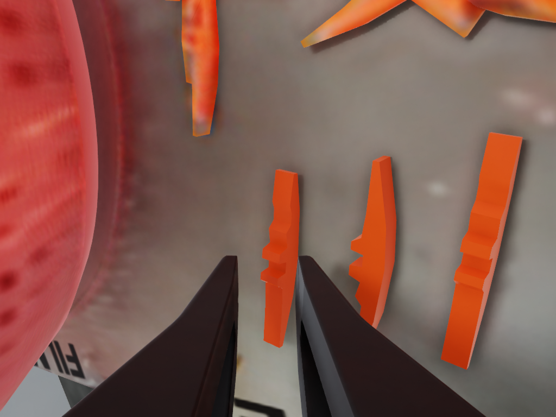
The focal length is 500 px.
In this photo, of the orange strip near (198, 64) and the loose orange rod near (472, 265), the more distant one is the orange strip.
In this photo, of the spot at pixel (231, 404) and the spot at pixel (194, 366), the more distant one is the spot at pixel (231, 404).
In this photo, of the spot at pixel (23, 267) and the spot at pixel (429, 392), the more distant one is the spot at pixel (23, 267).
In this photo, of the spot at pixel (61, 36) and the spot at pixel (472, 410), the more distant one is the spot at pixel (61, 36).
Seen from the camera, the spot at pixel (209, 77) lies at a depth of 13 centimeters.
